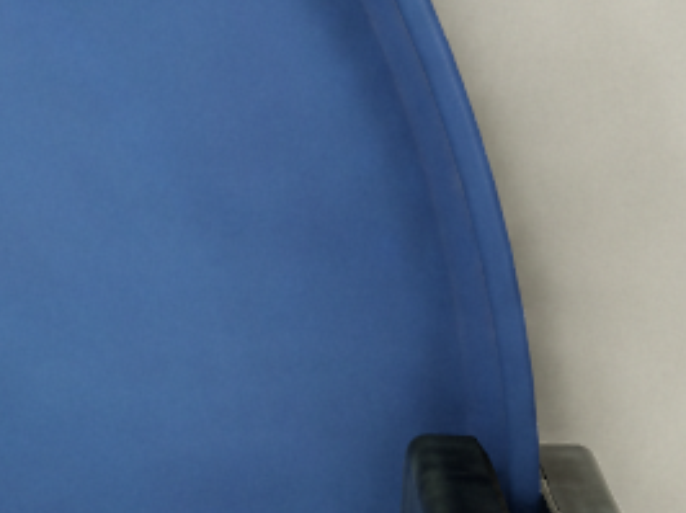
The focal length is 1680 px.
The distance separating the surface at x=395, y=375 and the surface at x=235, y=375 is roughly 1.7 centimeters.
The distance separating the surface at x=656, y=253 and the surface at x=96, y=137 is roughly 5.9 centimeters.
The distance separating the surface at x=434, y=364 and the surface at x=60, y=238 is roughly 4.2 centimeters.
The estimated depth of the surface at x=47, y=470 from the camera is 18.5 centimeters.
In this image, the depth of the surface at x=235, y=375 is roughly 17.7 centimeters.
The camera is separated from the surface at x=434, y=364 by 17.0 centimeters.
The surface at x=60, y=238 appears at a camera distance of 17.8 centimeters.
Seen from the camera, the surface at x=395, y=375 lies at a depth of 17.2 centimeters.
